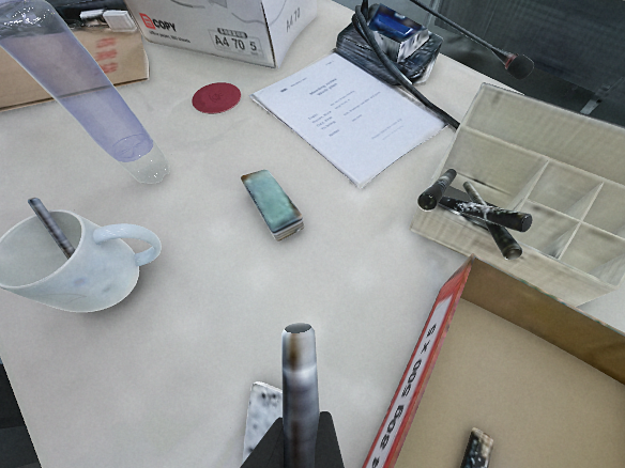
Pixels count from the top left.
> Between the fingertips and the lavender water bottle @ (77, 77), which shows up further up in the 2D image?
the lavender water bottle @ (77, 77)
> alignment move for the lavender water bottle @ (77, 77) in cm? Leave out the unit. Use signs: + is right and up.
(-25.6, +17.6)
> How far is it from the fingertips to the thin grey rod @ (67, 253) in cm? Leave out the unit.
34.1
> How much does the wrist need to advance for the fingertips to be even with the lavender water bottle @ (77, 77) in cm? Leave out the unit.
23.6
